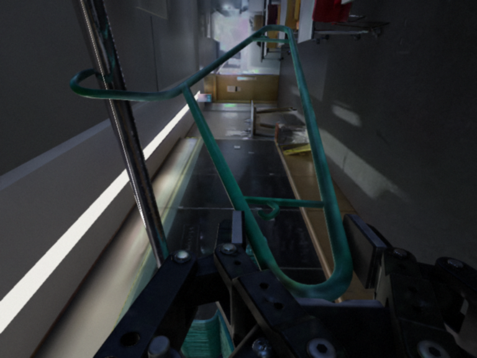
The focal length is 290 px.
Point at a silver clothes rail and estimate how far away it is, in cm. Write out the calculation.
Location: (132, 150)
Edge pixels: (130, 183), (149, 177)
Span in the image = √((149 − 130)² + (183 − 177)²) = 20 px
Actual span ≈ 2.5 cm
Depth = focal length × actual span / span in the image = 290 × 2.5 / 20 = 36.2 cm
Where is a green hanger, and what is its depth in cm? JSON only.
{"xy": [331, 212], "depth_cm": 16.4}
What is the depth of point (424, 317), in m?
0.08
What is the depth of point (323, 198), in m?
0.17
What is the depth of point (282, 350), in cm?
6.8
